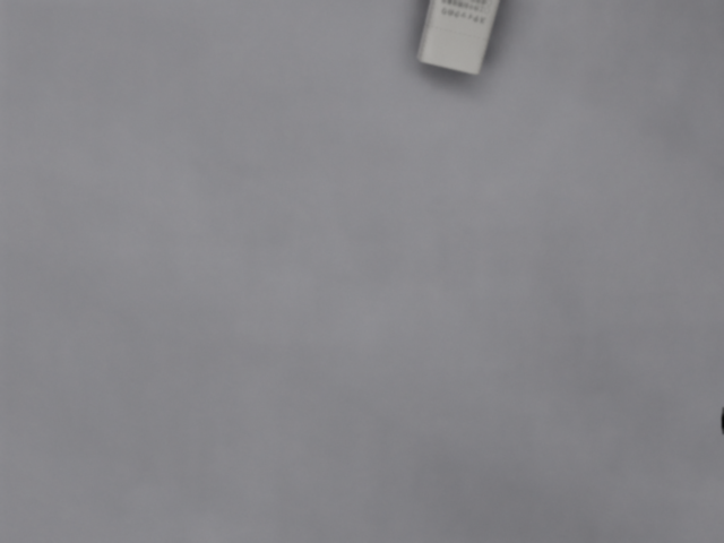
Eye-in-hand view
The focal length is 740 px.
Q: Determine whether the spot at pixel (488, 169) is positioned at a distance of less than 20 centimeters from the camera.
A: no
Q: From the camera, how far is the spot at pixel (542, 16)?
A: about 24.1 centimeters
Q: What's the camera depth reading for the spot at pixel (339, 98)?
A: about 25.0 centimeters
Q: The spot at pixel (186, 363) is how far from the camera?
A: about 28.0 centimeters
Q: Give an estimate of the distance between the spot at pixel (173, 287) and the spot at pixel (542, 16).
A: about 15.8 centimeters
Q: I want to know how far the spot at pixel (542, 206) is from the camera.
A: about 26.0 centimeters
